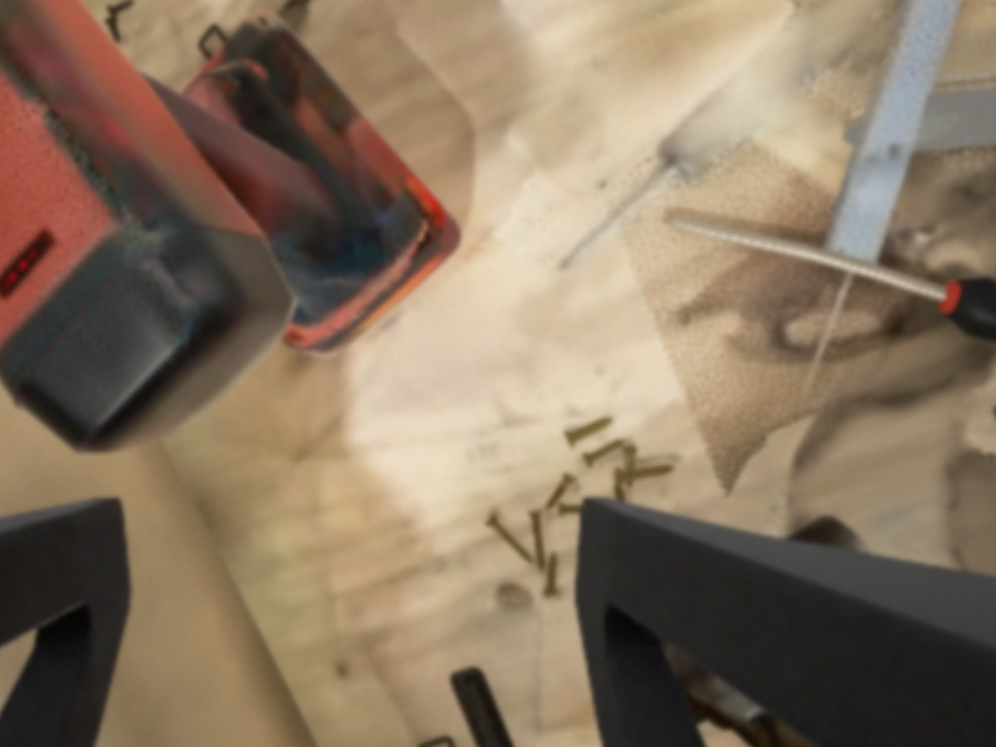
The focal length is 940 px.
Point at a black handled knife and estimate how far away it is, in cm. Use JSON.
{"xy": [982, 108], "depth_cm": 31.2}
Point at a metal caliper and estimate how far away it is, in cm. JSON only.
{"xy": [912, 33], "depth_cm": 31.7}
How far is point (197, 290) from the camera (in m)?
0.160
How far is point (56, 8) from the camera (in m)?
0.185
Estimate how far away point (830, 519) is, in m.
0.329
